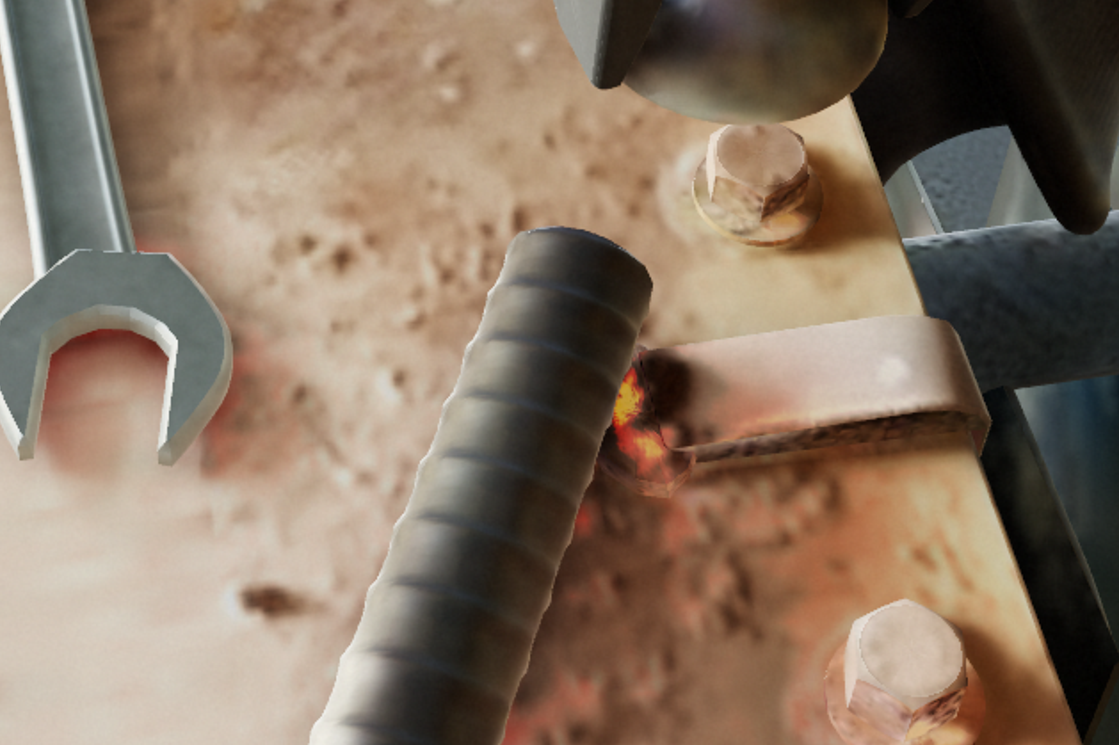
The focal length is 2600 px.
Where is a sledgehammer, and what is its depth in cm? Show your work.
Position in the image: (509, 550)
Edges: (416, 478), (570, 540)
Size in the image = sqrt((570 - 416)^2 + (540 - 478)^2) = 166 px
Real size: about 2.3 cm
Depth = focal length * real size / size in the image = 2600 * 2.3 / 166 = 36.0 cm
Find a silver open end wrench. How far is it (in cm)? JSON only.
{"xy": [70, 271], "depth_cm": 39.5}
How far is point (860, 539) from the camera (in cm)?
38.2
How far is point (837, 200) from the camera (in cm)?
42.8
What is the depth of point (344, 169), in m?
0.424
